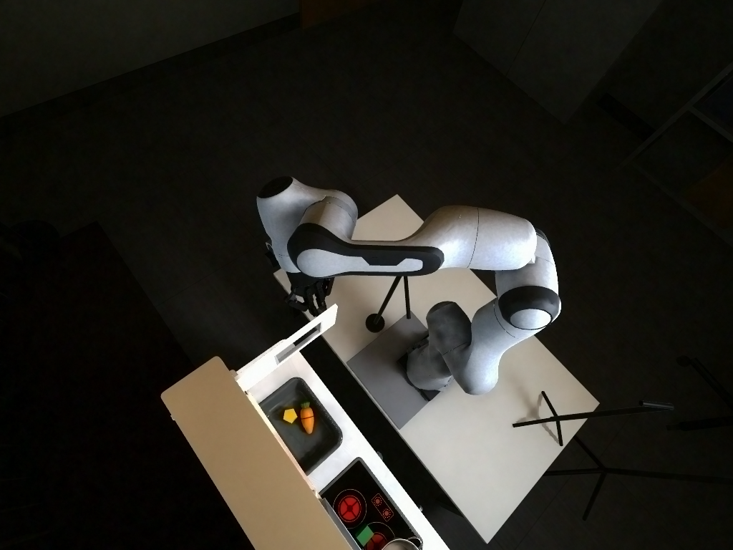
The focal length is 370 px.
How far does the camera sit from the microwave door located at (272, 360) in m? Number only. 0.80
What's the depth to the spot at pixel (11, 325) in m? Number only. 1.59
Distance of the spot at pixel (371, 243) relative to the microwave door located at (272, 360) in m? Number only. 0.37
